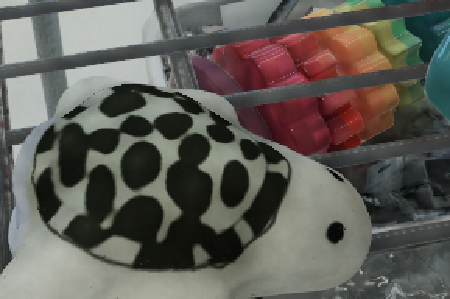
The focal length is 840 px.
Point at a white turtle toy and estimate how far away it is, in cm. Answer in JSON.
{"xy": [100, 232], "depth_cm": 12.9}
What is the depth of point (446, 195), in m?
0.71
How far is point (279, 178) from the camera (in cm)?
14.2
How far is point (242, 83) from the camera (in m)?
0.70
